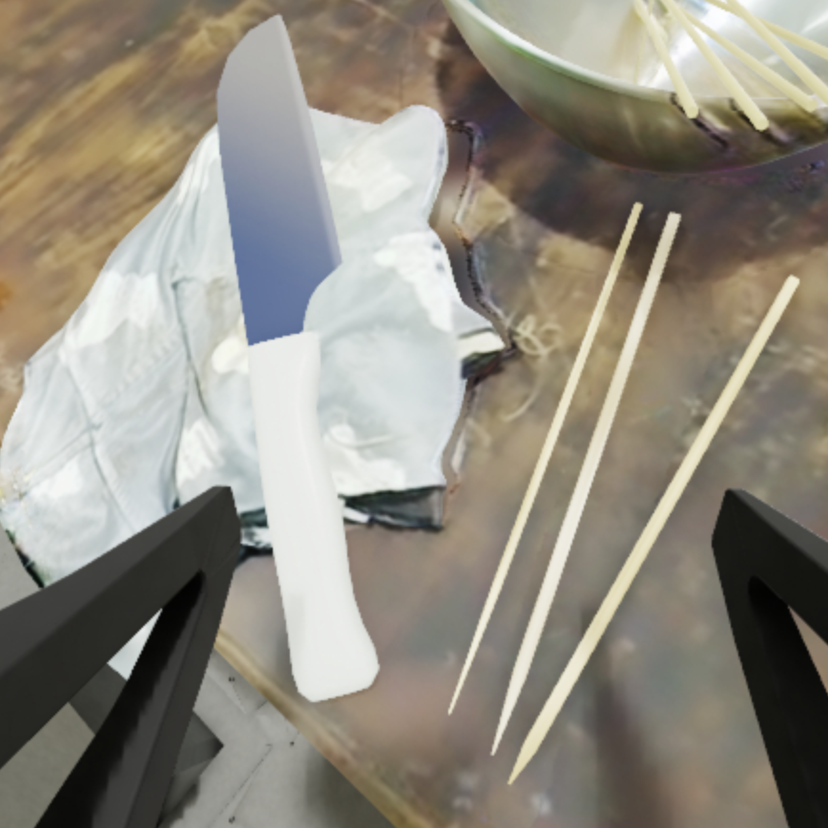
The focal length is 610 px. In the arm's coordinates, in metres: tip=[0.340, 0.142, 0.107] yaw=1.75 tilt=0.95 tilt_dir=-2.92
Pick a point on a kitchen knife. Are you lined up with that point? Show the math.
Kitchen knife: at (248, 98)
Where the gripper would land if lowered straight down: (489, 568)
Gap right in the picture ≈ -0.098 m
Gap up in the picture ≈ 0.175 m
Picture right, in the arm's axes = (cos(yaw), sin(yaw)) = (cos(1.75), sin(1.75)) = (-0.178, 0.984)
Picture up, in the arm's axes = (-sin(yaw), cos(yaw)) = (-0.984, -0.178)
Move = gap right · picture right + gap up · picture up = -0.098 · (-0.178, 0.984) + 0.175 · (-0.984, -0.178) = (-0.155, -0.128) m
Goal = tip + move = (0.340, 0.142) + (-0.155, -0.128) = (0.185, 0.014) m
Length of the move = √((-0.155)² + (-0.128)²) = 0.201 m
Lined up (within 0.02 m)? 0.201 ≥ 0.02, so no
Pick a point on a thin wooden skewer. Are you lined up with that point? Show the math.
Thin wooden skewer: at (664, 245)
Where the gripper would land if lowered straight down: (489, 568)
Gap right in the picture ≈ 0.076 m
Gap up in the picture ≈ 0.135 m
Picture right, in the arm's axes = (cos(yaw), sin(yaw)) = (cos(1.75), sin(1.75)) = (-0.178, 0.984)
Picture up, in the arm's axes = (-sin(yaw), cos(yaw)) = (-0.984, -0.178)
Move = gap right · picture right + gap up · picture up = 0.076 · (-0.178, 0.984) + 0.135 · (-0.984, -0.178) = (-0.146, 0.051) m
Goal = tip + move = (0.340, 0.142) + (-0.146, 0.051) = (0.194, 0.193) m
Length of the move = √((-0.146)² + 0.051²) = 0.155 m
Lined up (within 0.02 m)? 0.155 ≥ 0.02, so no
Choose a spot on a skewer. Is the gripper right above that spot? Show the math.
Skewer: at (525, 754)
Where the gripper would land if lowered straight down: (489, 568)
Gap right in the picture ≈ 0.012 m
Gap up in the picture ≈ -0.054 m
Picture right, in the arm's axes = (cos(yaw), sin(yaw)) = (cos(1.75), sin(1.75)) = (-0.178, 0.984)
Picture up, in the arm's axes = (-sin(yaw), cos(yaw)) = (-0.984, -0.178)
Move = gap right · picture right + gap up · picture up = 0.012 · (-0.178, 0.984) + (-0.054) · (-0.984, -0.178) = (0.051, 0.021) m
Goal = tip + move = (0.340, 0.142) + (0.051, 0.021) = (0.391, 0.163) m
Length of the move = √(0.051² + 0.021²) = 0.055 m
Lined up (within 0.02 m)? 0.055 ≥ 0.02, so no
